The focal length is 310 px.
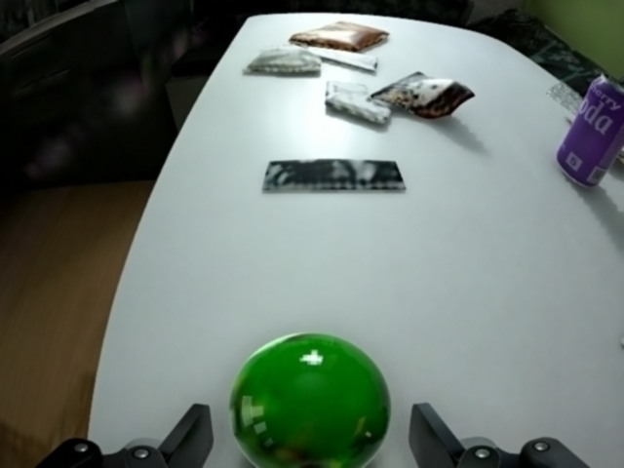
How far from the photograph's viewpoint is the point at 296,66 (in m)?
0.38

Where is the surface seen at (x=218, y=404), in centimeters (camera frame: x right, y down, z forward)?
(-4.7, 8.6, 13.5)

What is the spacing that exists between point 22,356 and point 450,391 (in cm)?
140.2

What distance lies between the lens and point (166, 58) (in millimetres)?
1073

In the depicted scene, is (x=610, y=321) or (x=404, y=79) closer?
(x=610, y=321)

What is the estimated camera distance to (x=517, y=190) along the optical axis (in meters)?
0.24

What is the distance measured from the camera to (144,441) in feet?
0.25

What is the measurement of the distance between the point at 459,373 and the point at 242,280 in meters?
0.14

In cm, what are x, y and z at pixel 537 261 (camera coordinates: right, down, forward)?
(17.1, 2.1, 19.0)

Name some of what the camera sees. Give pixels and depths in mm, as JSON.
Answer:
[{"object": "orange-brown angular slab", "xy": [369, 35], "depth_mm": 493}, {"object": "grey-green flat slab", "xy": [286, 53], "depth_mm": 418}, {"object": "curved angular fragment", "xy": [446, 97], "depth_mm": 291}, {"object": "dark strip", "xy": [332, 171], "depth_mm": 245}, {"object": "green ball", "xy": [302, 426], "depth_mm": 88}, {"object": "whitish flat angular slab", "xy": [358, 58], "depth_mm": 422}]

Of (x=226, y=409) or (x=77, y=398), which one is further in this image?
(x=77, y=398)

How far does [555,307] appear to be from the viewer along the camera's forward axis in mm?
165

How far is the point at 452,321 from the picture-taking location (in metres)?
0.17

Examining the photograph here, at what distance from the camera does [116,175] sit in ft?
4.35

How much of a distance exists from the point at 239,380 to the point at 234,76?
0.40 meters

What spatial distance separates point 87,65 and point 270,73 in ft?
3.27

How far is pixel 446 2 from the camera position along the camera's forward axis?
1059mm
